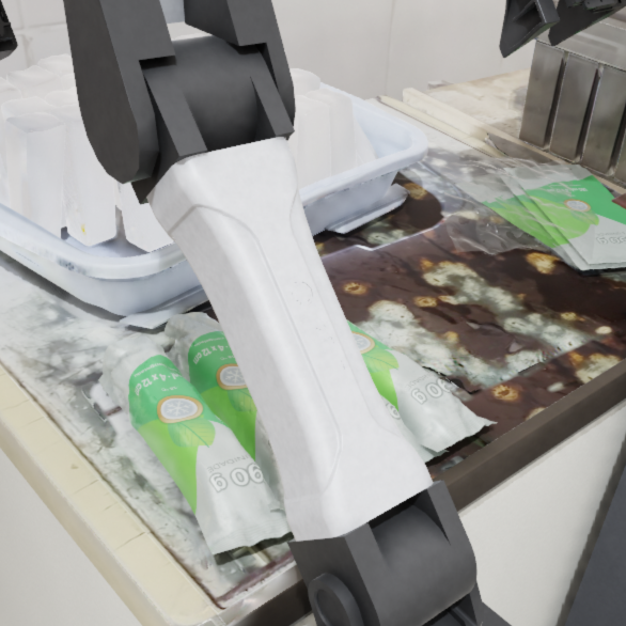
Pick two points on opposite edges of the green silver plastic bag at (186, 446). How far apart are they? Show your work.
Physical size ~ 5.4 cm
Edge pixels: (162, 463), (224, 422)
Apparent size = sqrt((224 - 162)**2 + (463 - 422)**2) = 74 px
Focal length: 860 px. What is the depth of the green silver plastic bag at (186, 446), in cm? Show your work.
Depth = focal length * physical size / apparent size = 860 * 5.4 / 74 = 62.8 cm
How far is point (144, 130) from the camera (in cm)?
39.9
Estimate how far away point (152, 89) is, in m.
0.399
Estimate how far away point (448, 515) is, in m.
0.442
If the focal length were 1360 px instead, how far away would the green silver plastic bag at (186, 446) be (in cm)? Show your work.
Depth = focal length * physical size / apparent size = 1360 * 5.4 / 74 = 99.2 cm
